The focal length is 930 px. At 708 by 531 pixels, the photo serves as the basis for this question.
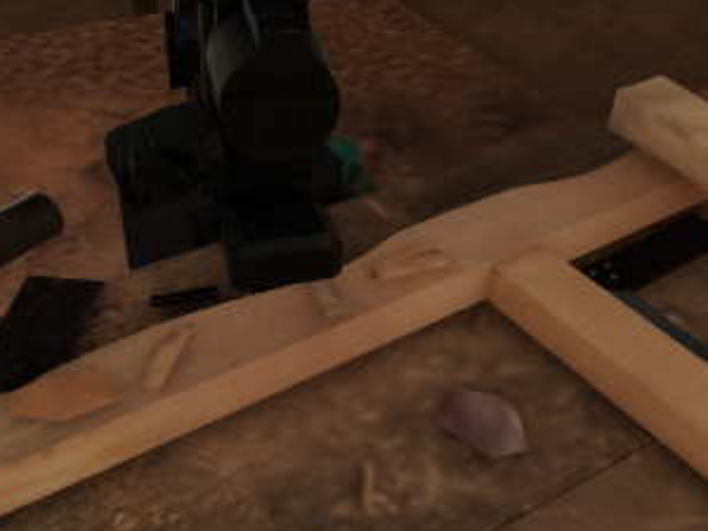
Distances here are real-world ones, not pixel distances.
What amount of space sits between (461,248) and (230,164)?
0.557ft

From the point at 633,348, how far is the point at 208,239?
33.8 cm

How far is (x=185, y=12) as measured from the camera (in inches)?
25.71

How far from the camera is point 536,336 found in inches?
23.21

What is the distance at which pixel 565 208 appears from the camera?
65.7cm

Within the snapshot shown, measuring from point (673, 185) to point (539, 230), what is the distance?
13.2 centimetres

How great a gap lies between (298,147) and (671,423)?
0.26m

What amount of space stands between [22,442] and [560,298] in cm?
32.1

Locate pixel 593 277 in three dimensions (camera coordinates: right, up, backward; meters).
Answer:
(0.164, -0.008, -0.630)

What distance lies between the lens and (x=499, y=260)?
0.61 metres

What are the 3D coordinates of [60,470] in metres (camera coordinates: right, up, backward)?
(-0.148, -0.104, -0.479)

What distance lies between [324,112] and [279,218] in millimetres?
89

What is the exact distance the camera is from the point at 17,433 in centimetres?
47.5

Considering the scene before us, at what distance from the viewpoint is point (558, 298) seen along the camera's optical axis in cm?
58.0

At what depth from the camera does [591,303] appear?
577mm

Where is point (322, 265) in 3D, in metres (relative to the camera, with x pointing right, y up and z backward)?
(-0.017, 0.000, -0.503)

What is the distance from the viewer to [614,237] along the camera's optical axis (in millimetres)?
680

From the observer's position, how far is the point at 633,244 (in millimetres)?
662
